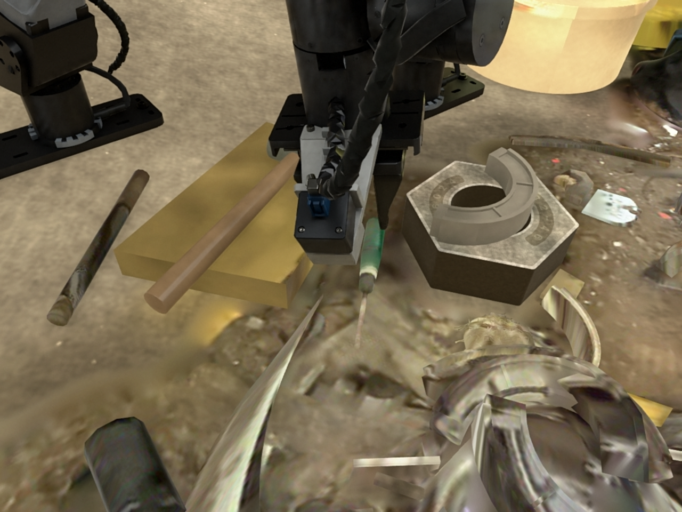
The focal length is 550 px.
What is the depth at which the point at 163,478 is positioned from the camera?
1.043 ft

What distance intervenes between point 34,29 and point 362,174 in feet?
1.124

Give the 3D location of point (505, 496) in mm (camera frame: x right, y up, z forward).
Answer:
(79, -115, 261)

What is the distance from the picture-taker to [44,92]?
21.50 inches

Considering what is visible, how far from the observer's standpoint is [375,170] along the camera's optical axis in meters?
0.362

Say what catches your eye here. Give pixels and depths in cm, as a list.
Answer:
- green handled screwdriver [366, 284]: 45.2 cm
- black cylinder [115, 450]: 32.2 cm
- curved blade [237, 447]: 32.3 cm

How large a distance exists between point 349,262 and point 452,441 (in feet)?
0.412

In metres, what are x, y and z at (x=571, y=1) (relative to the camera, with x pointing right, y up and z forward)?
(0.271, 0.298, 0.640)

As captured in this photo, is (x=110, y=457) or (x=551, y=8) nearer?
(x=110, y=457)

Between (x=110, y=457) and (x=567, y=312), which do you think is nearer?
(x=110, y=457)

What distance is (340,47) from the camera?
1.022 feet

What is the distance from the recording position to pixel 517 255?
0.437m

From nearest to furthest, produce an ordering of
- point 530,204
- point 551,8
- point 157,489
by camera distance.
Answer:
point 157,489, point 530,204, point 551,8

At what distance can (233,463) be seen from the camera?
31.5cm

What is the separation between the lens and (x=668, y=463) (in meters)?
0.291

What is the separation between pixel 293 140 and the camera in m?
0.357

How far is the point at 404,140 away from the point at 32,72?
0.376 meters

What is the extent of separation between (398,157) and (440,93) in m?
0.350
